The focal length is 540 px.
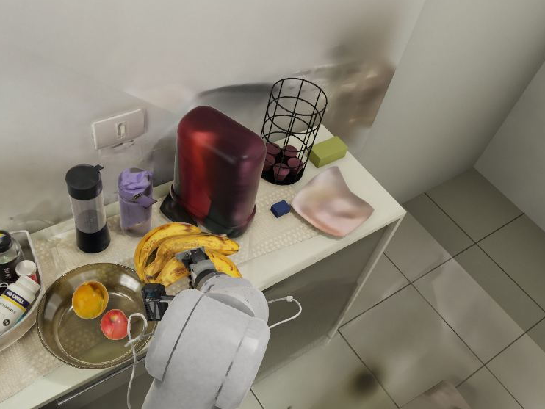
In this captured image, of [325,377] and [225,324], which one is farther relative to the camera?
[325,377]

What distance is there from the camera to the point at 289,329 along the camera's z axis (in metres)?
1.803

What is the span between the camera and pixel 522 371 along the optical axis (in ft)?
7.697

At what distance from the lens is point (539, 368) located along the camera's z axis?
7.775 ft

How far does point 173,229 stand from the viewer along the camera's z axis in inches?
45.27

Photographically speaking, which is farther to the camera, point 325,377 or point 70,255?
point 325,377

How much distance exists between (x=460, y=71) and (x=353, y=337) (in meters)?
1.163

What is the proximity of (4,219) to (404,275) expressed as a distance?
1839 millimetres

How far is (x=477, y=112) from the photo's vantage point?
2546mm

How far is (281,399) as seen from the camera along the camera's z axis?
2088 millimetres

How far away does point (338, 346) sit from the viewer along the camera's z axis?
7.446 ft

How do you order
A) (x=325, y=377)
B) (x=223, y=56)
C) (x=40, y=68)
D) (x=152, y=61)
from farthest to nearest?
(x=325, y=377) > (x=223, y=56) > (x=152, y=61) > (x=40, y=68)

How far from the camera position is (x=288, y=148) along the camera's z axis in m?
1.588

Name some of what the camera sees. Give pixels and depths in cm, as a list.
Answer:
- pale pink curved sheet [337, 206]: 146.8 cm
- olive-green box [320, 156]: 158.3 cm
- orange fruit [84, 299]: 113.8 cm

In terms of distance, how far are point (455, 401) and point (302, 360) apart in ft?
2.111

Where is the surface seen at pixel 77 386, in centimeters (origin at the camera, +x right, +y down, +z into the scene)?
(-40.4, 37.7, 110.9)

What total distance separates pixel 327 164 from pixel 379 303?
1.039 meters

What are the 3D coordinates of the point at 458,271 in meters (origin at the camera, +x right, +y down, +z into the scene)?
(0.904, 0.325, 2.635)
